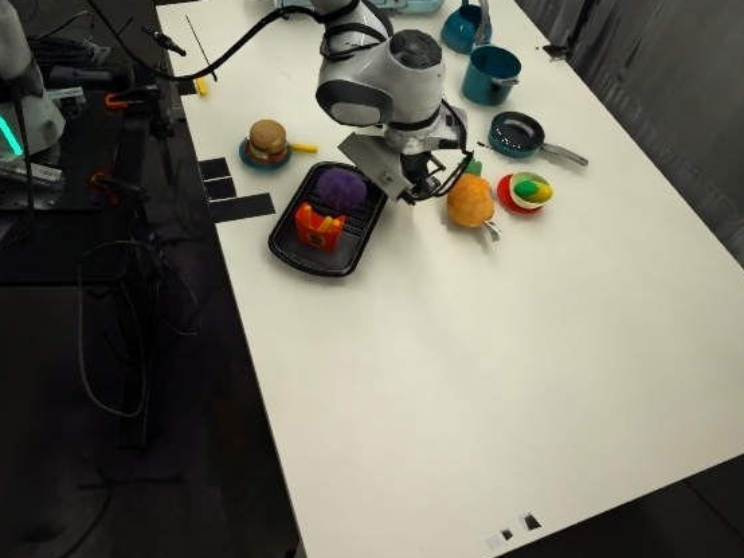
Tell me how far into the scene the orange pineapple at (477, 192) sits, measured from the camera. (Unit: centimetres)

99.8

To pick up the purple toy eggplant at (336, 194), how wide is it across in centimetres?

8.3

Say the depth of the teal pot at (492, 74). (Unit: centimetres)

131.5

Estimate the teal pot at (492, 74)'s real width, not how big it looks in the image. (Unit: centimetres)

11.5

